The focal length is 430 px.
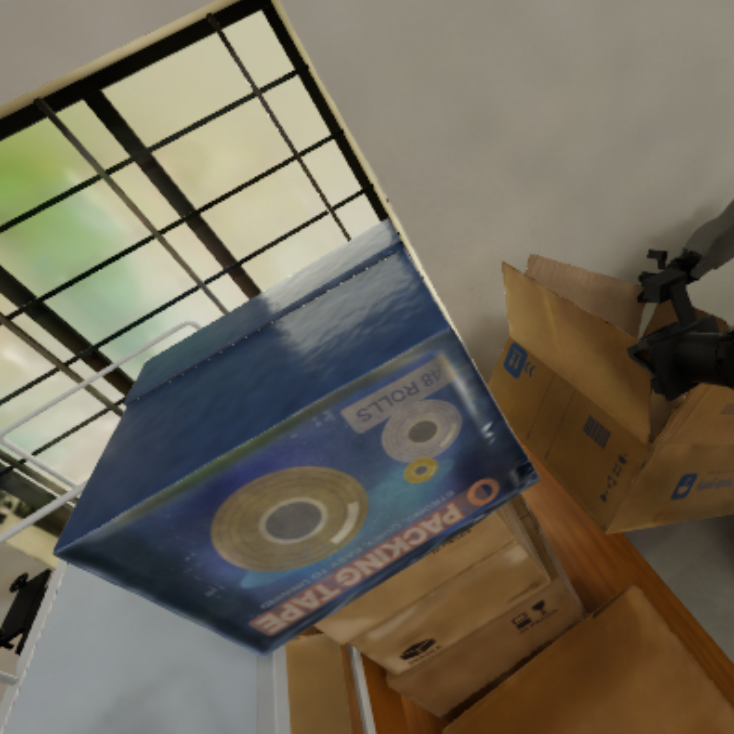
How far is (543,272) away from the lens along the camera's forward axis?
0.888 m

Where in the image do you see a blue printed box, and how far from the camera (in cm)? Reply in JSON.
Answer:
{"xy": [292, 417], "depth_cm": 42.2}

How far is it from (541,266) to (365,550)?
26.03 inches

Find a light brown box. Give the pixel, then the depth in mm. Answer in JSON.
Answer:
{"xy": [491, 593], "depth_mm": 767}

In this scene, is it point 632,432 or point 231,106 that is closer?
point 632,432

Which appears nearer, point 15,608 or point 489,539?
point 489,539

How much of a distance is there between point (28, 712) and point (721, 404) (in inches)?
43.25

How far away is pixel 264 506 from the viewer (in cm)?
48.3

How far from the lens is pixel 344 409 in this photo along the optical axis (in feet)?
1.401

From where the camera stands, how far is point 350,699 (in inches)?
30.15

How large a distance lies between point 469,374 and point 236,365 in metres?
0.277

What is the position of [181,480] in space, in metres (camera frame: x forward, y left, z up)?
(0.445, 0.152, -0.085)

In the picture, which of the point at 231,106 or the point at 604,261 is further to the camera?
the point at 604,261

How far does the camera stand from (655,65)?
93.7cm

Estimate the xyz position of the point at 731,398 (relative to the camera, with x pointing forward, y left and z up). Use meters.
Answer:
(0.606, -0.571, -0.042)

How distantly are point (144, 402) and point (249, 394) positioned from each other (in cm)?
19.3

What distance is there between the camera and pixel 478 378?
1.412 feet

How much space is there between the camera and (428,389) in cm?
42.6

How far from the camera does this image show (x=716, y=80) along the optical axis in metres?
0.990
